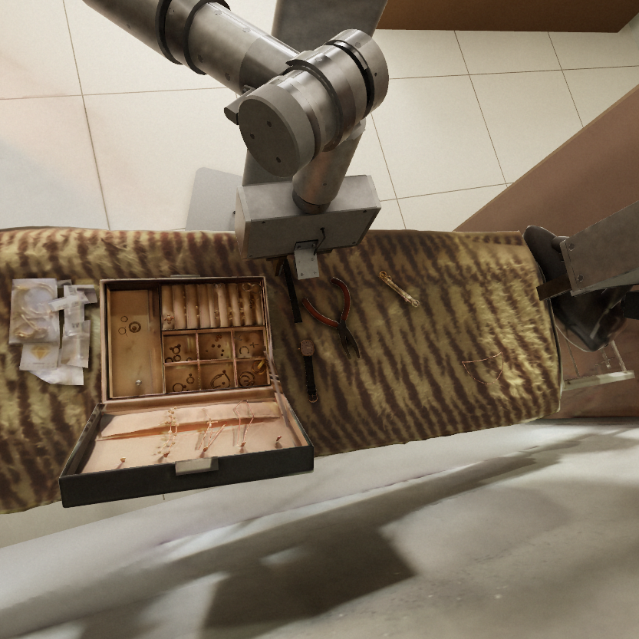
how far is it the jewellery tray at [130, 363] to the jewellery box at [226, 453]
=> 19.7 centimeters
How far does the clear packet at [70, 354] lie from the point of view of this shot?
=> 50.9 centimeters
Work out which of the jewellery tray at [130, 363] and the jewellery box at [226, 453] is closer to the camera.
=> the jewellery box
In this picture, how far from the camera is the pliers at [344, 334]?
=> 61.2 centimeters
